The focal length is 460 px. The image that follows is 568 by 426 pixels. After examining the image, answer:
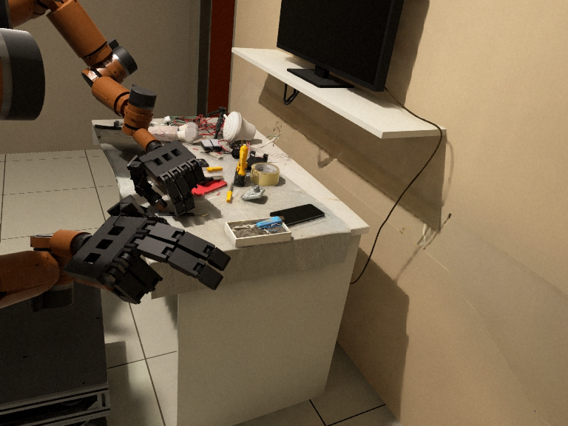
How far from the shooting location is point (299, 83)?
165.2cm

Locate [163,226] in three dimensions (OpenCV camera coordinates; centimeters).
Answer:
(-19.0, 2.2, 72.0)

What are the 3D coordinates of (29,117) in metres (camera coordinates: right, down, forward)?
(-0.356, -0.134, 0.637)

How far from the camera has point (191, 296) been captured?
4.110 ft

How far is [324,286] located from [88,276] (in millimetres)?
901

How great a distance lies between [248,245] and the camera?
1.232 m

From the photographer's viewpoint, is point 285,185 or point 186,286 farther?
point 285,185

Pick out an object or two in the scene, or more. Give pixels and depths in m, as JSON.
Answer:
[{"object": "black smartphone", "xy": [305, 214], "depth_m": 1.414}]

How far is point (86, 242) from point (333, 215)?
2.714 ft

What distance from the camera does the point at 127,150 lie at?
1.707 meters

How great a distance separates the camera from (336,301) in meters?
1.545

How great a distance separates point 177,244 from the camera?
70.1 centimetres

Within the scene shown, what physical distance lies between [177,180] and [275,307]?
1.638 feet

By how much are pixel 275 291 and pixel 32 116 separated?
2.963 ft

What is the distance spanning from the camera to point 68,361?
1.287m

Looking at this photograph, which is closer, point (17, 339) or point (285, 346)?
point (17, 339)

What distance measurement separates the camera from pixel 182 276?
118.1 centimetres

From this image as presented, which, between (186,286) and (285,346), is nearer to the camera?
(186,286)
